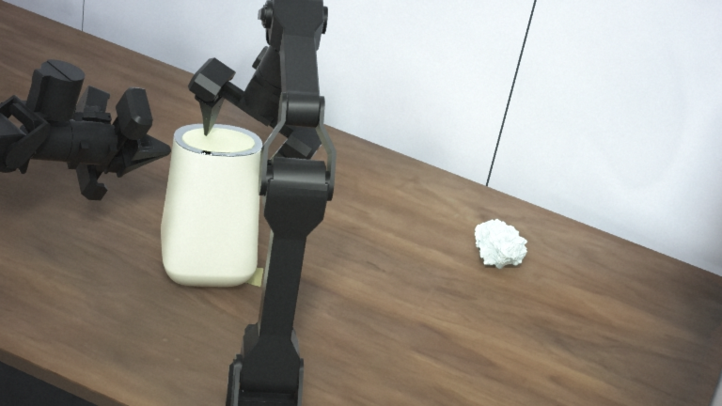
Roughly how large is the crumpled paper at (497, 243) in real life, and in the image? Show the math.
Physical size ≈ 6.8 cm
Edge pixels: (478, 248), (523, 237)
Size in pixels = √((523 - 478)² + (248 - 237)²) = 46 px
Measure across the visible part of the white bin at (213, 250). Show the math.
Physical size ≈ 13.0 cm
Edge pixels: (164, 205), (259, 205)
Size in pixels = 259 - 164 = 95 px
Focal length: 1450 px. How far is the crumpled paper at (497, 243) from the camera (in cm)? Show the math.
Depth = focal length × physical size / size in pixels = 1450 × 6.8 / 46 = 214.3 cm
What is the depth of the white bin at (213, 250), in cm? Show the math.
Depth = focal length × physical size / size in pixels = 1450 × 13.0 / 95 = 198.4 cm
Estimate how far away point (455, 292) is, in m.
2.099
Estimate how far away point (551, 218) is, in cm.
228.5
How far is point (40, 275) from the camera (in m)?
1.985
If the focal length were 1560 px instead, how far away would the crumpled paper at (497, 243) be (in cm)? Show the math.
Depth = focal length × physical size / size in pixels = 1560 × 6.8 / 46 = 230.6 cm
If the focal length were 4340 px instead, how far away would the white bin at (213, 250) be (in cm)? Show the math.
Depth = focal length × physical size / size in pixels = 4340 × 13.0 / 95 = 593.9 cm
